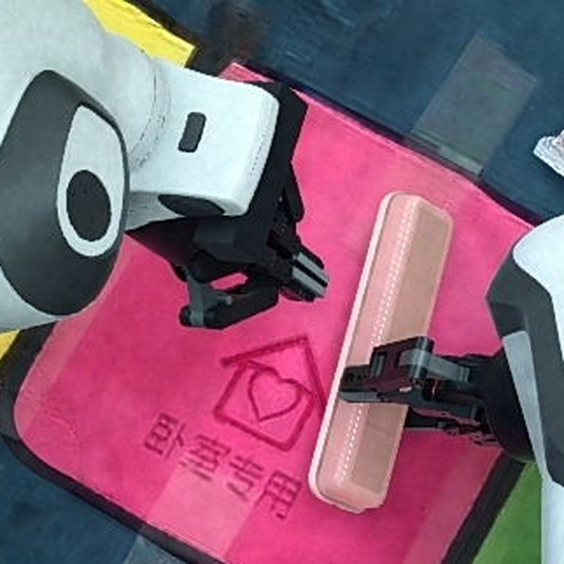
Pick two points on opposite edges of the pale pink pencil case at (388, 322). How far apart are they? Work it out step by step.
True size ~ 19.8 cm
Edge pixels: (341, 507), (421, 198)
Size in the image = sqrt((421 - 341)**2 + (507 - 198)**2) = 319 px
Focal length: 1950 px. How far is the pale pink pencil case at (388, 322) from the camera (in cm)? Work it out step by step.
Distance = focal length * true size / size in the image = 1950 * 19.8 / 319 = 121.0 cm
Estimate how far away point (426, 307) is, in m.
1.209
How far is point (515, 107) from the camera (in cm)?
128.3
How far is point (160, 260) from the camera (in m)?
1.228
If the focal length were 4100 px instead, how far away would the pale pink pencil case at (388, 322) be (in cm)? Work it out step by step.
Distance = focal length * true size / size in the image = 4100 * 19.8 / 319 = 254.5 cm
